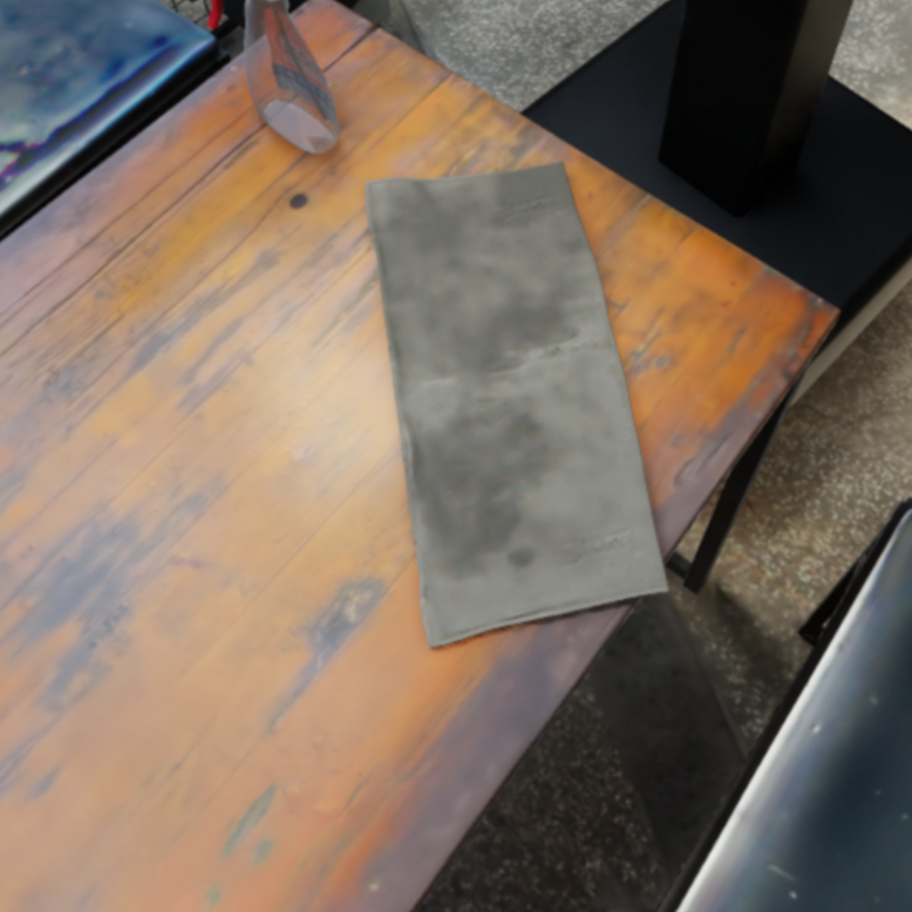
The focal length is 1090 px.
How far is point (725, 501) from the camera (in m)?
1.27
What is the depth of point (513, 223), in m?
0.97
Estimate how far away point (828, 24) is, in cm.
130.9
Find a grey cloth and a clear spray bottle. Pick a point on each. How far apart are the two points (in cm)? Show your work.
Grey cloth: pixel (559, 431), depth ≈ 86.6 cm
Clear spray bottle: pixel (287, 77), depth ≈ 92.1 cm
Difference in the image plane ≈ 37.2 cm
Depth difference = 92.1 - 86.6 = 5.5 cm
Total distance = sqrt(difference in the image plane^2 + depth difference^2) = sqrt(37.2^2 + 5.5^2) = 37.6 cm
